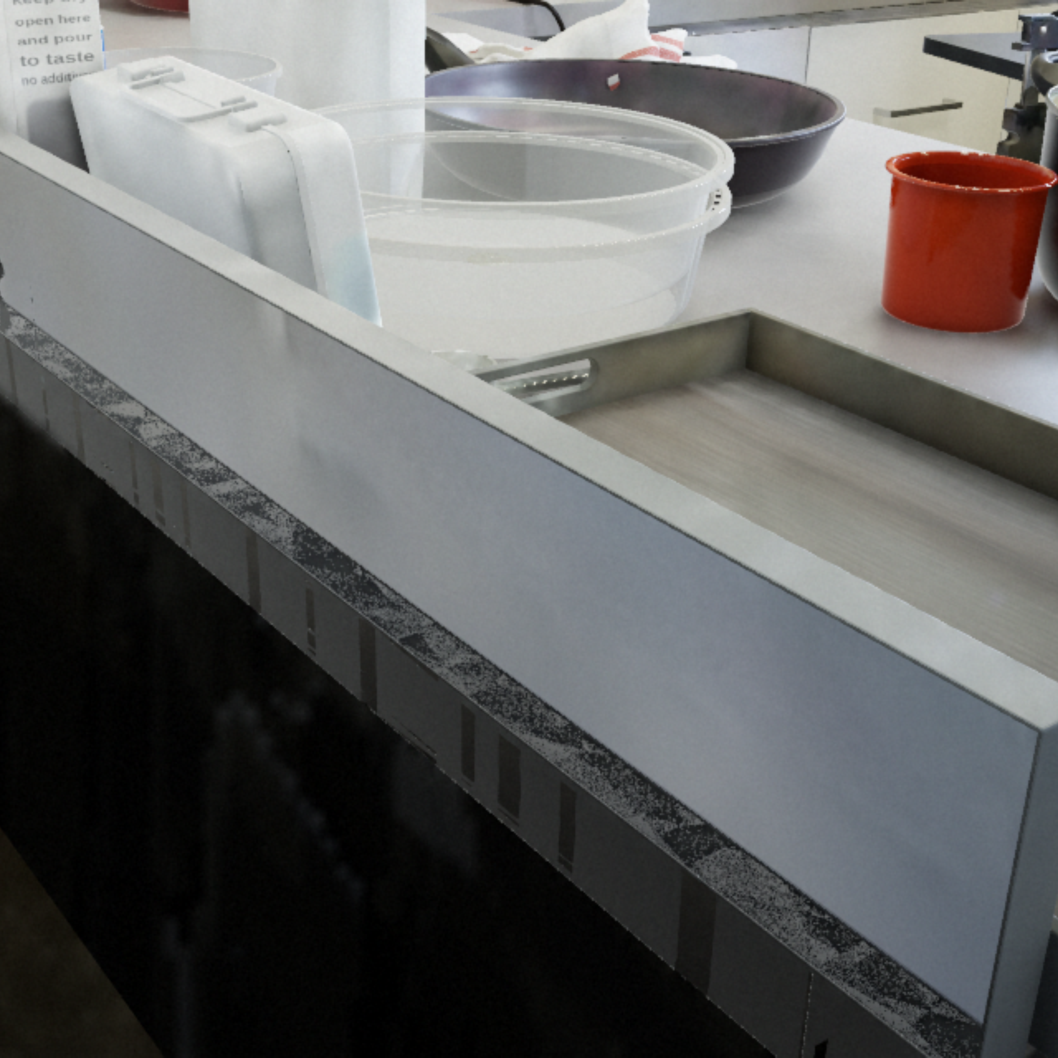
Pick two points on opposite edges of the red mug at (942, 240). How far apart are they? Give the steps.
Real size ≈ 8.0 cm
Endpoints: (886, 236), (1038, 247)
Size in the image = √((1038 - 886)² + (247 - 236)²) = 152 px
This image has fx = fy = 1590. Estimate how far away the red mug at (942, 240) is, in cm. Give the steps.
Distance from the camera = focal length · real size / size in the image = 1590 · 8.0 / 152 = 83.7 cm
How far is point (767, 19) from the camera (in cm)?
221.2
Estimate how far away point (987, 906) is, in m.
0.37
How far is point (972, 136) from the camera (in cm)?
257.0
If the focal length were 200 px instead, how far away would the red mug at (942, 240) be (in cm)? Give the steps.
Distance from the camera = focal length · real size / size in the image = 200 · 8.0 / 152 = 10.5 cm
